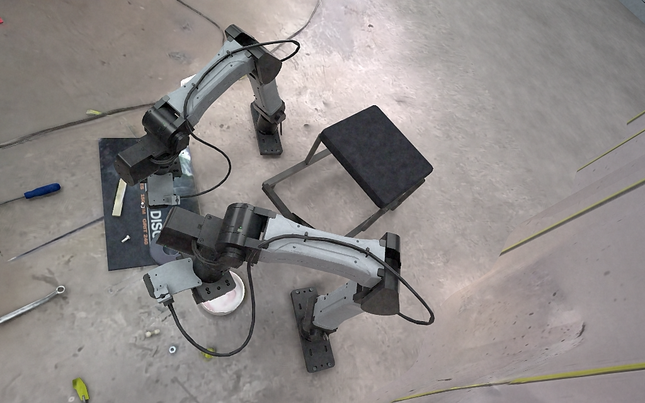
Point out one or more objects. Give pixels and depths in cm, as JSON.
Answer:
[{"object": "silver double ended wrench", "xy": [22, 310], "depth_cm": 76.0}, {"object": "low stool", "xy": [371, 134], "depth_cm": 103.9}, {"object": "pale yellow bar", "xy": [121, 197], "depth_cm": 93.5}]

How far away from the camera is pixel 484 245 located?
51.18 inches

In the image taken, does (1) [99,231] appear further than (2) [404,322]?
No

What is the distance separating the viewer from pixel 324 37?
1551mm

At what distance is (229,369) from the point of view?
0.845 m

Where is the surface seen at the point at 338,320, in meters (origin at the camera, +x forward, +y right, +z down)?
(0.765, 0.033, 0.242)

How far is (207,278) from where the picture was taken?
0.631 metres

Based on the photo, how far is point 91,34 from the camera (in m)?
1.155

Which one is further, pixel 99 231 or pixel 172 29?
pixel 172 29

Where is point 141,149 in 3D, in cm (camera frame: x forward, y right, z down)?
(72.2, -34.6, -9.9)

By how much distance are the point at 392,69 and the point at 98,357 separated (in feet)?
4.702

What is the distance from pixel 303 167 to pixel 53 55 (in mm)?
776

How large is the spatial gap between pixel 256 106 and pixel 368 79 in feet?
2.093

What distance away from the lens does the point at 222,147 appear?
1.123m

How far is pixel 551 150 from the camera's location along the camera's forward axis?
173.3 centimetres

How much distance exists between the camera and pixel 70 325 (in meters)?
0.783

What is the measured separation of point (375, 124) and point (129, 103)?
706 millimetres

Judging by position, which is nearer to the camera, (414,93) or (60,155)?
(60,155)
